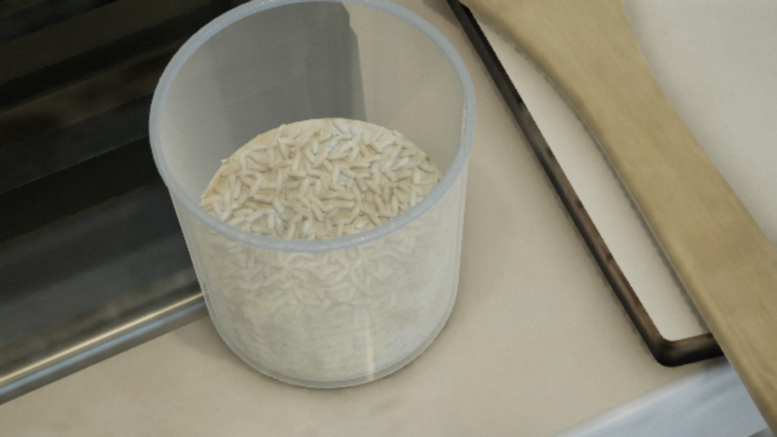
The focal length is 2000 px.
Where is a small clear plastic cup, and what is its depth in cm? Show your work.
Location: (392, 67)
Opposite edges: (169, 194), (465, 194)
Size in pixels = 465 - 169 = 296 px
Physical size ≈ 6.2 cm
Distance = focal length * physical size / size in pixels = 2000 * 6.2 / 296 = 41.9 cm
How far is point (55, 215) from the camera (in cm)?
49.2
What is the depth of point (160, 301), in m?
0.470
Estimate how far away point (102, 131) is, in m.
0.458
